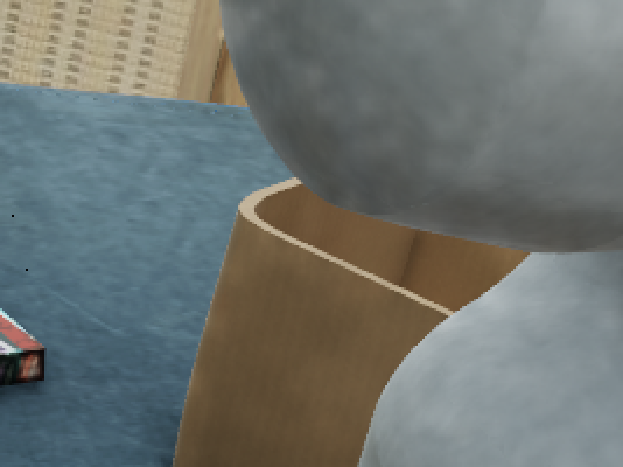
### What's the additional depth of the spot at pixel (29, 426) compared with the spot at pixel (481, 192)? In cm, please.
51.6 centimetres

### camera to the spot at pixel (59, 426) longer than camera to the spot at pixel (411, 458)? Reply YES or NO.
YES

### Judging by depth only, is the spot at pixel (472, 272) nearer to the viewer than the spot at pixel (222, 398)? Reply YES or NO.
NO

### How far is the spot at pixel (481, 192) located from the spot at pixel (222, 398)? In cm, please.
48.0 centimetres

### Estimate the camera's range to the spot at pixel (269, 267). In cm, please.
75.8 centimetres

